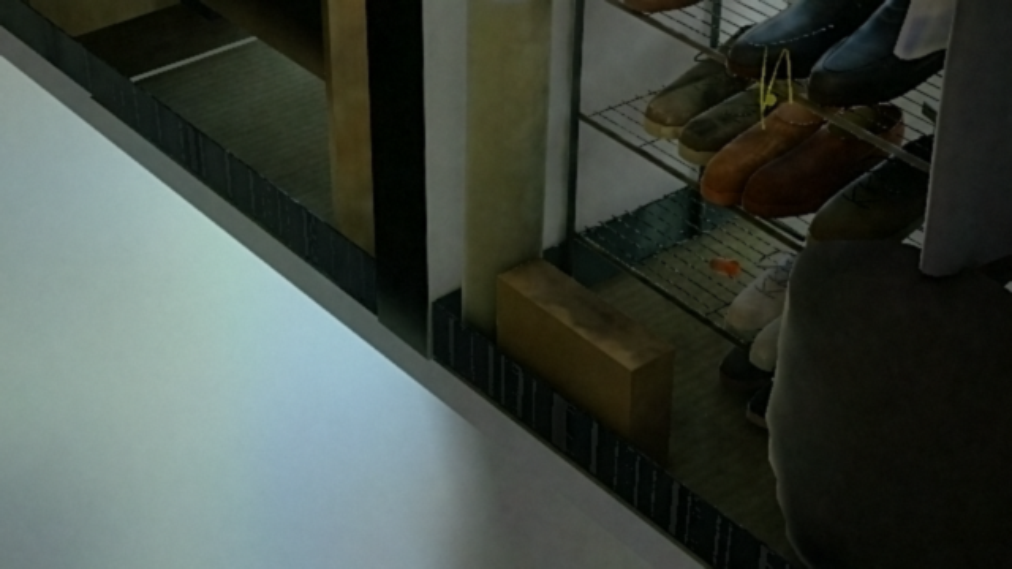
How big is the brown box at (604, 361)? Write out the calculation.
Physical size ≈ 30.2 cm
Edges: (496, 282), (671, 410)
Apparent size = sqrt((671 - 496)^2 + (410 - 282)^2) = 217 px
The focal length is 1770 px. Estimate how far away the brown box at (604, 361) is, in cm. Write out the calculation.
Distance from the camera = focal length * physical size / apparent size = 1770 * 30.2 / 217 = 246.3 cm
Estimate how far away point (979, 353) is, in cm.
187.8
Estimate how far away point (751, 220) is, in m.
2.371
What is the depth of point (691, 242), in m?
2.932
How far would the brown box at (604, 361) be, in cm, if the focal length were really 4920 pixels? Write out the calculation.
Distance from the camera = focal length * physical size / apparent size = 4920 * 30.2 / 217 = 684.7 cm
